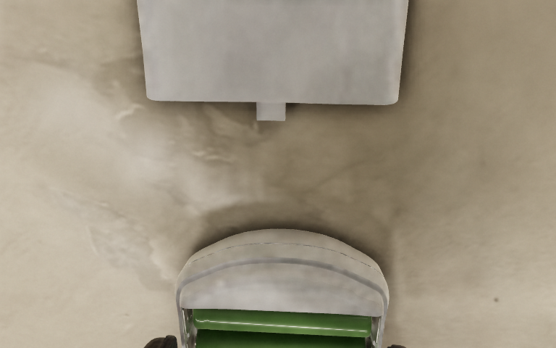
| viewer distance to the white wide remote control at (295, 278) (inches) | 3.6 |
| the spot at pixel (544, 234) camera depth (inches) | 4.1 |
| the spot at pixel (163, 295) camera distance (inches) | 4.7 |
